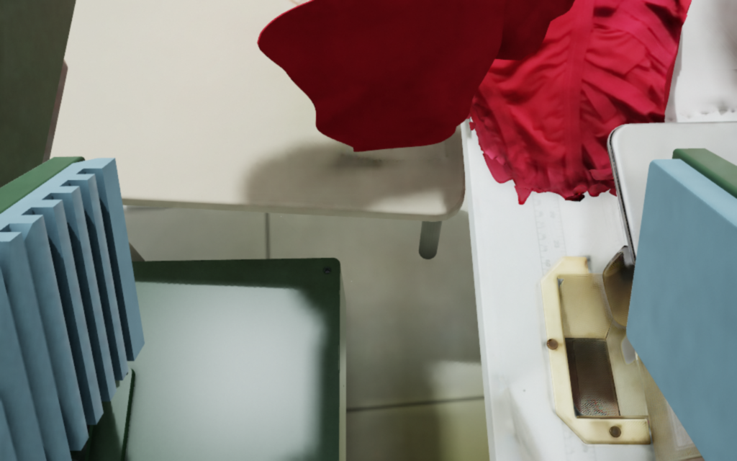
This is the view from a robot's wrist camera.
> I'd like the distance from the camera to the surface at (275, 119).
Depth: 942 millimeters.
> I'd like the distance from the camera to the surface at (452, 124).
Depth: 379 millimeters.
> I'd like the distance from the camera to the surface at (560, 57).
Depth: 515 millimeters.
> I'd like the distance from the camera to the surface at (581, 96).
Depth: 516 millimeters.
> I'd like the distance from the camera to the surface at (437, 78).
Depth: 362 millimeters.
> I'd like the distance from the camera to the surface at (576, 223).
Depth: 551 millimeters.
